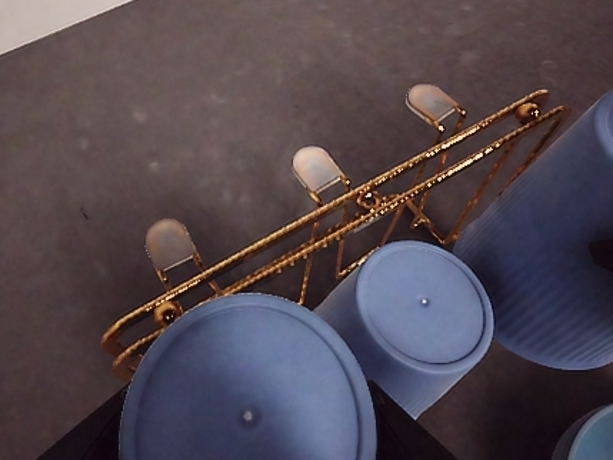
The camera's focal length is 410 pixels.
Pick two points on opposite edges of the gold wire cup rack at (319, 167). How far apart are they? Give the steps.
Actual span ≈ 20.7 cm
Edge pixels: (101, 339), (544, 106)
Apparent span = √((544 - 101)² + (339 - 106)²) = 501 px
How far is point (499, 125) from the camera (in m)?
0.40
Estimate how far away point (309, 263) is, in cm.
25.5
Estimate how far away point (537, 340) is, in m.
0.18
